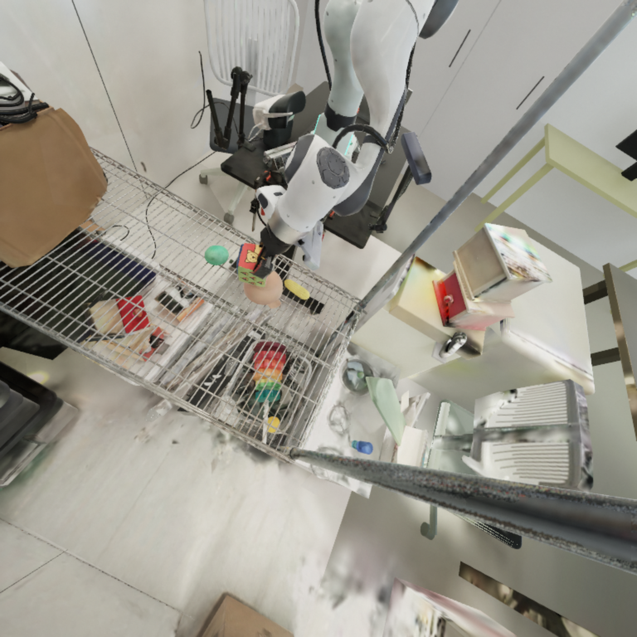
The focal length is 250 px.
Q1. I want the one farther from the camera, the office chair at 250,60 or the small red box at 464,310.
A1. the office chair

Q2. I want the one farther from the camera, the surface at 610,18 or the surface at 432,483.
A2. the surface at 610,18

Q3. I want the one farther from the camera, the surface at 622,529 or the surface at 353,76.
A3. the surface at 353,76

Q4. I want the one farther from the camera, the surface at 201,415 or the surface at 387,291.
A4. the surface at 387,291

Q5. Need depth of the surface at 519,254 from the camera. No need to be exact. Say it as you would aloud.
A5. sixty-eight centimetres

